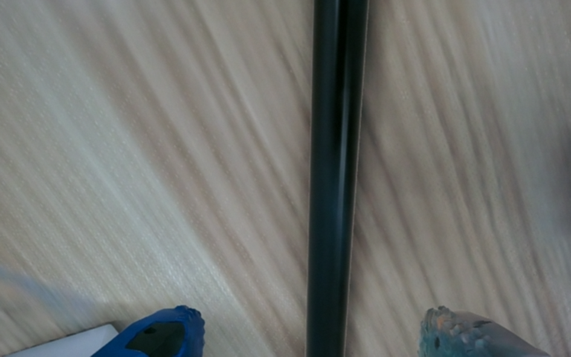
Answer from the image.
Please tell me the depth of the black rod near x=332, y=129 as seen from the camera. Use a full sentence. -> The picture puts the black rod near x=332, y=129 at a depth of 0.141 metres.
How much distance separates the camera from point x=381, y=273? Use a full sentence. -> Point x=381, y=273 lies at roughly 0.176 metres from the camera.
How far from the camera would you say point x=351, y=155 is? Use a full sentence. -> The distance between the lens and point x=351, y=155 is 0.145 metres.
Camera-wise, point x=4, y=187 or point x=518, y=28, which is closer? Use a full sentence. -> Of point x=518, y=28 and point x=4, y=187, the one nearer the lens is point x=518, y=28.
